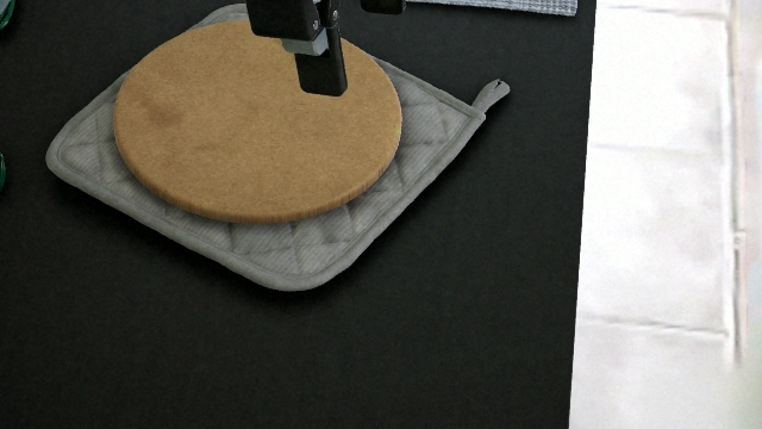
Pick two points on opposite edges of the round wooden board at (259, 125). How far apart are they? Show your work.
Actual size ~ 18.2 cm
Edges: (116, 98), (395, 151)
Size in the image = sqrt((395 - 116)**2 + (151 - 98)**2) = 284 px
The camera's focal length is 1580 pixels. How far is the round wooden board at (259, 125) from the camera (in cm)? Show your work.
Depth = focal length * actual size / size in the image = 1580 * 18.2 / 284 = 101.3 cm
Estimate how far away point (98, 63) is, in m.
1.077
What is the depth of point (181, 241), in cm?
94.5
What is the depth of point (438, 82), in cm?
106.9
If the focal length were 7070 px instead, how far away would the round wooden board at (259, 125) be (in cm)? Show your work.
Depth = focal length * actual size / size in the image = 7070 * 18.2 / 284 = 453.1 cm
